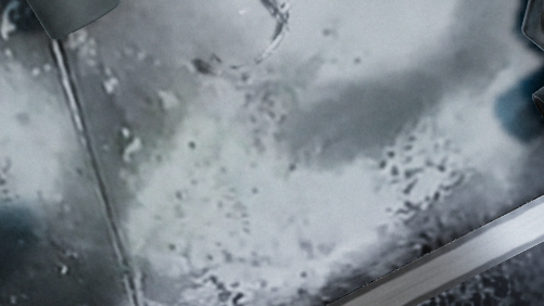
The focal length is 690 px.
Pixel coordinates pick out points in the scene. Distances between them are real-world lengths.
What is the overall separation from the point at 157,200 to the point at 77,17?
0.074 m

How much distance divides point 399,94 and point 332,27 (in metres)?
0.032

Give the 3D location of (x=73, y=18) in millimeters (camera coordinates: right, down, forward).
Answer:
(-52, -35, 179)

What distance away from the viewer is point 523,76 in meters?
0.224

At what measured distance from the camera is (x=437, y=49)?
219 mm

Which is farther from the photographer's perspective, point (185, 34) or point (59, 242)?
point (59, 242)

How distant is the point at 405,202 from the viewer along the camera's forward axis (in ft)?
0.784

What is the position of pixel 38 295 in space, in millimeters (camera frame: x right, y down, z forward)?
(-82, 50, 242)

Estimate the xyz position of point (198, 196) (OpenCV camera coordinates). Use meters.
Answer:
(-0.025, 0.015, 0.232)

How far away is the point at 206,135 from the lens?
224mm

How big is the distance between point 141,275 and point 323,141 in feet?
0.261

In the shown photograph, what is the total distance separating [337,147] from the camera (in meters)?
0.229

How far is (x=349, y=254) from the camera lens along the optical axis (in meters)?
0.245

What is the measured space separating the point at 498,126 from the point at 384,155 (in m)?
0.039

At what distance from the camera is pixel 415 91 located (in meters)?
0.224

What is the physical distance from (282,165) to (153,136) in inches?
1.72

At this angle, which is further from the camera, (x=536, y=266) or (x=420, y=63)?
(x=536, y=266)

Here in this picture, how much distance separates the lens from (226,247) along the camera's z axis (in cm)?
24.1

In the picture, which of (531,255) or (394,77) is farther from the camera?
(531,255)

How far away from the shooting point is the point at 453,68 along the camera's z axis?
222 millimetres

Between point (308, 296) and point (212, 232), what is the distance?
0.044 meters
